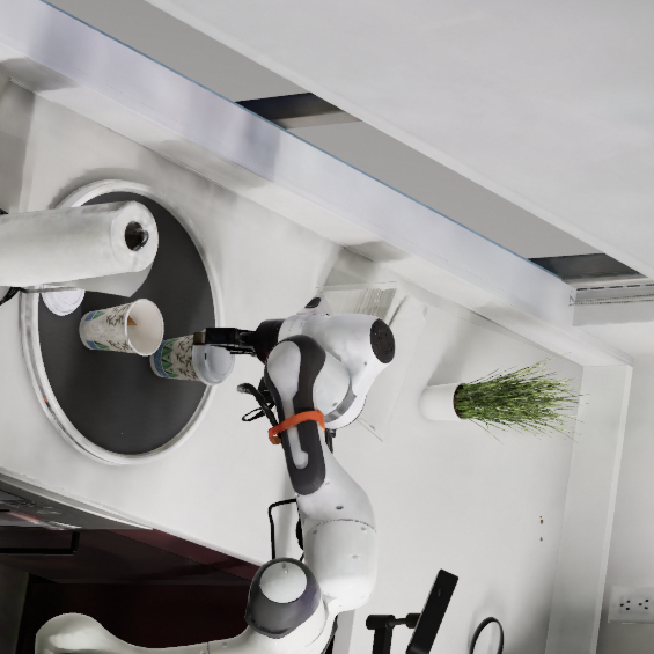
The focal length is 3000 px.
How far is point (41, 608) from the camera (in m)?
5.814
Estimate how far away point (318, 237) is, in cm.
522.5
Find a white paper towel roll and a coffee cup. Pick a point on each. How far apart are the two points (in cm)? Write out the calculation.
White paper towel roll: at (29, 245), depth ≈ 444.0 cm
Coffee cup: at (148, 317), depth ≈ 471.8 cm
Gap in the image plane ≈ 18.7 cm
Depth gap = 471.8 − 444.0 = 27.8 cm
Distance = √(gap in the image plane² + depth gap²) = √(18.7² + 27.8²) = 33.5 cm
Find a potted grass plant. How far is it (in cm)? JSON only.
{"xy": [492, 397], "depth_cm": 534.8}
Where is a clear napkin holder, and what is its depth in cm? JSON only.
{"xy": [360, 293], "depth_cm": 514.2}
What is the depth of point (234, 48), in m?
4.575
